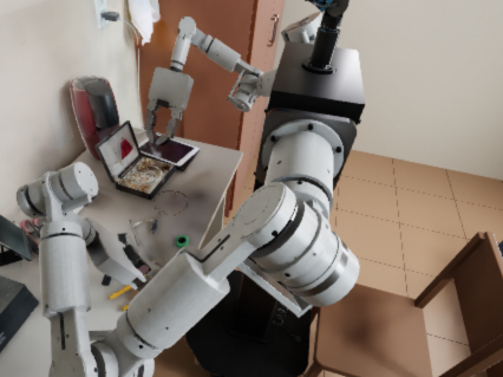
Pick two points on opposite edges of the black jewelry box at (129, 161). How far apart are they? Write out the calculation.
True size ≈ 27.2 cm
Edge pixels: (105, 137), (159, 191)
Apparent size = sqrt((159 - 105)^2 + (191 - 137)^2) = 76 px
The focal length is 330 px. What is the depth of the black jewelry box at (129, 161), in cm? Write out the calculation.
Distance = focal length * true size / apparent size = 330 * 27.2 / 76 = 118.1 cm
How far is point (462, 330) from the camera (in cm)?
178.0
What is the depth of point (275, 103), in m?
0.617
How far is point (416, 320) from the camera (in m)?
1.289
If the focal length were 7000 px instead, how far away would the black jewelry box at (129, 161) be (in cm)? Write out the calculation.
Distance = focal length * true size / apparent size = 7000 * 27.2 / 76 = 2505.3 cm
